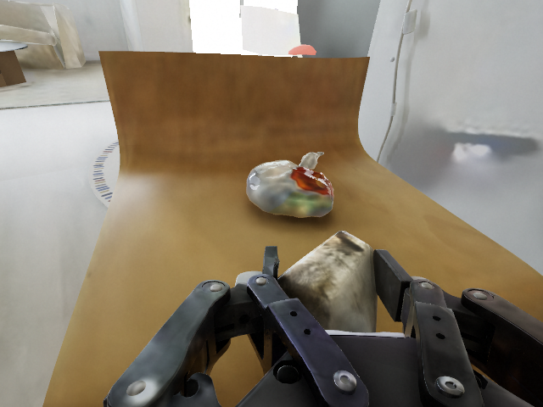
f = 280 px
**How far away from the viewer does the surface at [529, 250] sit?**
593 millimetres.

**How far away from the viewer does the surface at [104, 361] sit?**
154 millimetres.

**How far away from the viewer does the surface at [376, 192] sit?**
338 millimetres.

